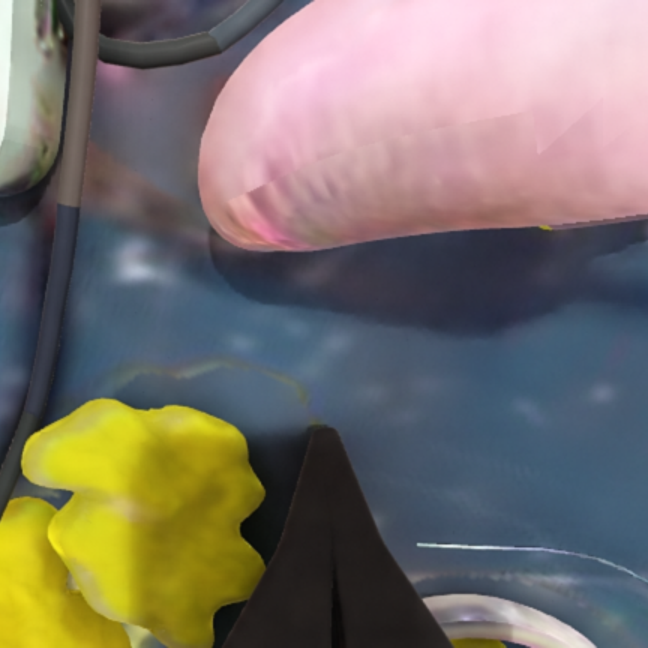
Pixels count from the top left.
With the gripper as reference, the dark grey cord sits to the left.
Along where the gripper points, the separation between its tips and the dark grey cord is three centimetres.
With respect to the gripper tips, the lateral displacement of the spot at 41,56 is five centimetres to the left.
